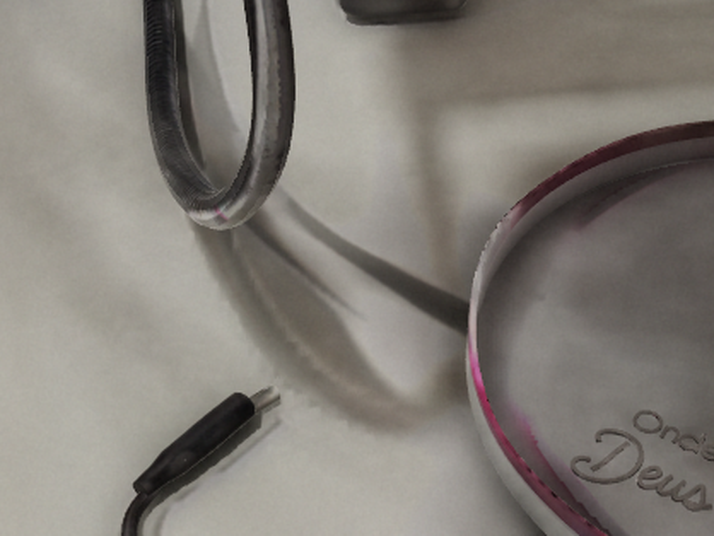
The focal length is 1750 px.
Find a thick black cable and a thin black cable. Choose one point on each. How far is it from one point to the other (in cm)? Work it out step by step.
Thick black cable: at (263, 7), depth ≈ 36.8 cm
Thin black cable: at (195, 437), depth ≈ 42.8 cm
Difference in the image plane ≈ 10.5 cm
Depth difference = 42.8 − 36.8 = 6.0 cm
Total distance = √(difference in the image plane² + depth difference²) = √(10.5² + 6.0²) = 12.1 cm
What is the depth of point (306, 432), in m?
0.442
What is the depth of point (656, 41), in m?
0.578
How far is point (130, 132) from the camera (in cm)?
52.3
